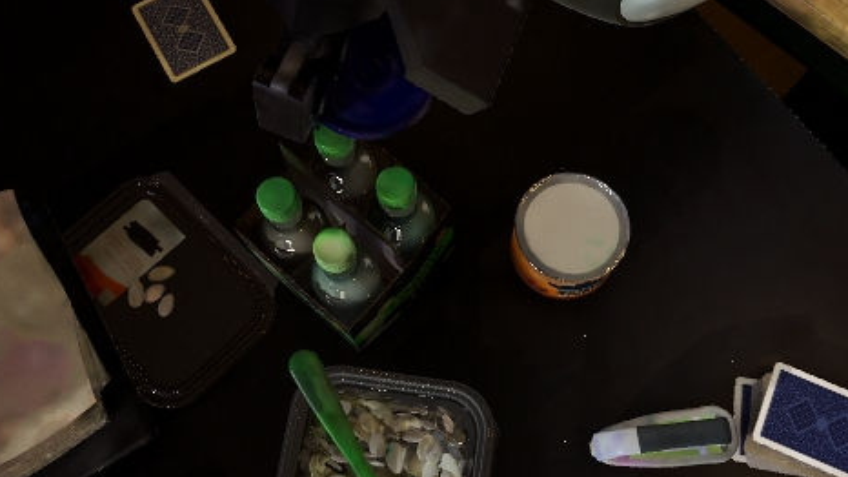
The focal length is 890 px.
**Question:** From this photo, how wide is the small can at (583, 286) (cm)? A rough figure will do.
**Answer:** 9 cm

